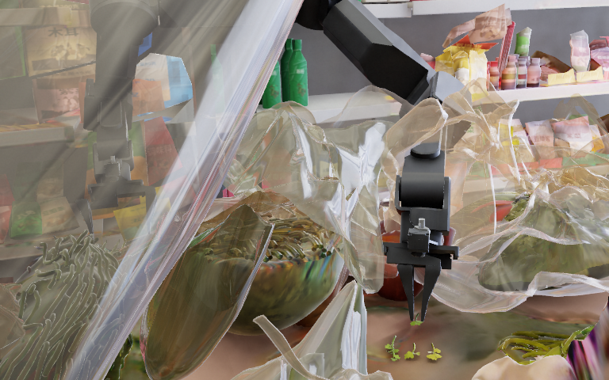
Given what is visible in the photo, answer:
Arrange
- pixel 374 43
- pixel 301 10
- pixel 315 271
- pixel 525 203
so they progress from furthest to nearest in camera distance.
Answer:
1. pixel 301 10
2. pixel 374 43
3. pixel 525 203
4. pixel 315 271

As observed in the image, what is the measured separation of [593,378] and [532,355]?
9.08 inches

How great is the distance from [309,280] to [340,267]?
2.07 inches

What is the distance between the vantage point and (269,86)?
7.018 feet

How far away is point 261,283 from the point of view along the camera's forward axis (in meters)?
0.63

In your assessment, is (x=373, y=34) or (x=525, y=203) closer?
(x=525, y=203)

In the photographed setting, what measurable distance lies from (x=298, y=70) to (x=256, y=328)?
5.268 feet

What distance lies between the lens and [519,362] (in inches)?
27.91

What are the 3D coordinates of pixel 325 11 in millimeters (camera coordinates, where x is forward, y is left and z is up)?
(1167, -42, 357)

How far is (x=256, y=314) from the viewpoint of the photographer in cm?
63.9

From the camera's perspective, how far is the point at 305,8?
3.916ft

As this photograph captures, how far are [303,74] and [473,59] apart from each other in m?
0.62

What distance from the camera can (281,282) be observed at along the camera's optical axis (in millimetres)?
633

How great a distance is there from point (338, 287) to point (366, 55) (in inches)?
19.64

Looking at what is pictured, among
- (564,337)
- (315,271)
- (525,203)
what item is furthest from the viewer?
(525,203)

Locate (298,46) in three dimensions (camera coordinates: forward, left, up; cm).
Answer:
(214.6, 2.2, 52.9)

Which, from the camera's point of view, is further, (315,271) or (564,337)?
(564,337)

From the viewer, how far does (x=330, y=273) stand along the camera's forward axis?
0.67m

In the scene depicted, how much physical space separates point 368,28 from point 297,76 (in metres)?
1.05

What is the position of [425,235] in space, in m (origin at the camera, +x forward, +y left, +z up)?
(0.705, -0.146, -0.055)

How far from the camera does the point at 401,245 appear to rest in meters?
0.78

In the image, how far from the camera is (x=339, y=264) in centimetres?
68.6
